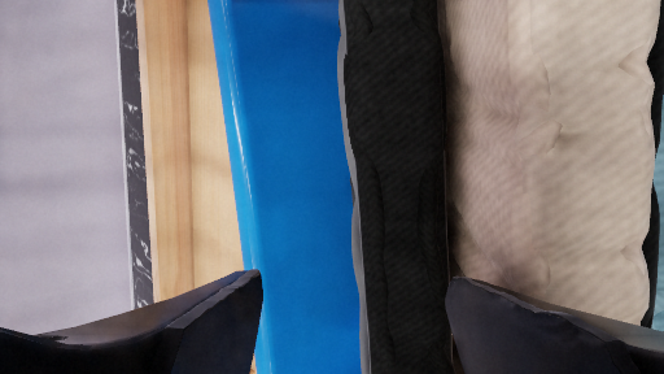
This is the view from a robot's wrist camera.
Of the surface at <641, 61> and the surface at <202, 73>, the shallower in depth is the surface at <641, 61>.
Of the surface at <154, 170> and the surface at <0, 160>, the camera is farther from the surface at <0, 160>.
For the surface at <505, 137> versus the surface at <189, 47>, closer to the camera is the surface at <505, 137>.
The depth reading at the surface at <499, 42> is 9.6 cm.
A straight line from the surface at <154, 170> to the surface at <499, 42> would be 47.7 cm long.
